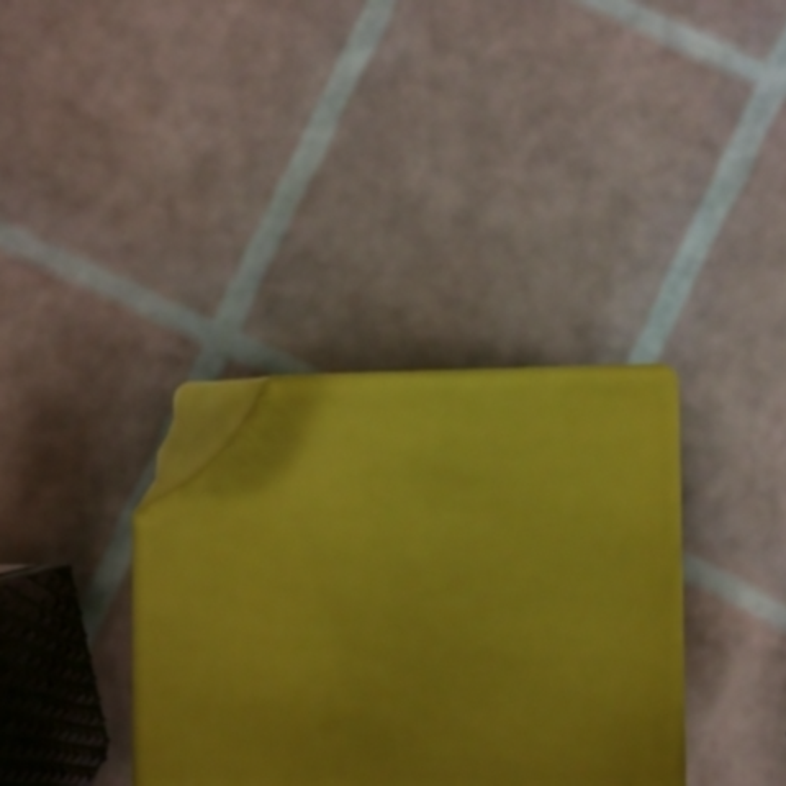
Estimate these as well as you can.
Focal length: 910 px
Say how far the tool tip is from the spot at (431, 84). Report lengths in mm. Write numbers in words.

Fifty-three millimetres.

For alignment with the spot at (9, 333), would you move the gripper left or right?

Left.

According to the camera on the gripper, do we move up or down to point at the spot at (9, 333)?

Up.

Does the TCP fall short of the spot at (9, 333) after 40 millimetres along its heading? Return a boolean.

False

